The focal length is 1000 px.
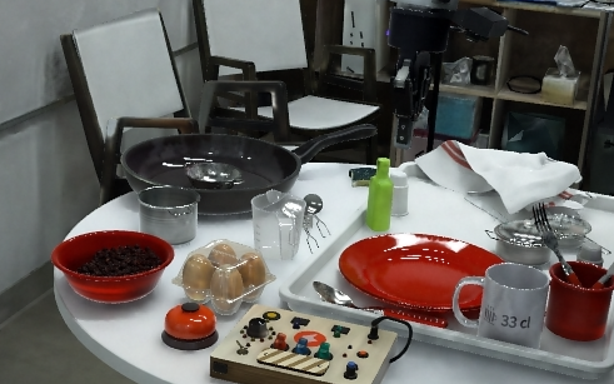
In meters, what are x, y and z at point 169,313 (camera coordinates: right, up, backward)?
(-0.172, -0.152, -1.254)

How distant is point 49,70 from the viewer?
2.756 meters

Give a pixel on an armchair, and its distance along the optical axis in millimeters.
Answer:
(246, 63), 3180 millimeters

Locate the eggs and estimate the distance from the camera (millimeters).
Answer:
(236, 273), 1310 millimeters

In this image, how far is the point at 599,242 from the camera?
1637 millimetres

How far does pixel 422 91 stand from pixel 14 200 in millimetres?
1764

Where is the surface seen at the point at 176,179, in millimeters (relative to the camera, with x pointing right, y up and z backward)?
(-234, 22, -1800)

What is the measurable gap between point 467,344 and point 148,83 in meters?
1.924

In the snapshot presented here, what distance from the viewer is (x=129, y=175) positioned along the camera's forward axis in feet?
5.493

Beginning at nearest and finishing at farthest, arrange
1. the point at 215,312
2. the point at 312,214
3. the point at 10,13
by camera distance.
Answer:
the point at 215,312
the point at 312,214
the point at 10,13

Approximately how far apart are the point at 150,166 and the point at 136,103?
45.55 inches

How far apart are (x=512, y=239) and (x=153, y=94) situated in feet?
5.619

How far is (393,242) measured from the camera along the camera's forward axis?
5.046 feet

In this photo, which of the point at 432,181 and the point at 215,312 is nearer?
the point at 215,312

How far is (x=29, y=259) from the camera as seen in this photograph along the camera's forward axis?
2.848 m

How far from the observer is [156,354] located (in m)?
1.226

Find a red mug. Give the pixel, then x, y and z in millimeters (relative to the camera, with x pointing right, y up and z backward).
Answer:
(590,319), at (372, -167, -1295)

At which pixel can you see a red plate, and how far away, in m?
(407, 280), 1.444 m

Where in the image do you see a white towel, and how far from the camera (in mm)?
(520, 173), 1733 mm

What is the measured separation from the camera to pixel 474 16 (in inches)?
45.54

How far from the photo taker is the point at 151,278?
4.373ft

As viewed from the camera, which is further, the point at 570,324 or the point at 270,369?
the point at 570,324

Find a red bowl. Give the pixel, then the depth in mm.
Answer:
(129, 285), 1313 mm
